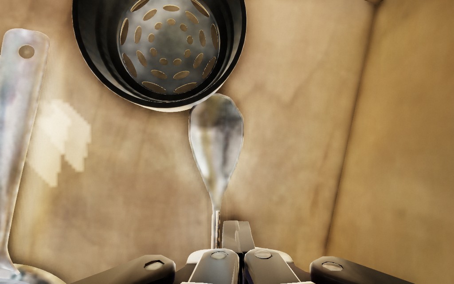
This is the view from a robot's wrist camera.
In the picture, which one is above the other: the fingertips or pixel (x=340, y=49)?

pixel (x=340, y=49)

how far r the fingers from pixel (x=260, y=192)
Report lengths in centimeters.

2.7

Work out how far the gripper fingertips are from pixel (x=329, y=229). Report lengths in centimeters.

5.3

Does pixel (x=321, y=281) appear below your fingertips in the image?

yes

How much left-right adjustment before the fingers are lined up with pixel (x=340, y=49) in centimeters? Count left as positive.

-5.7

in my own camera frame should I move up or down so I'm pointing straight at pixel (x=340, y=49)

up

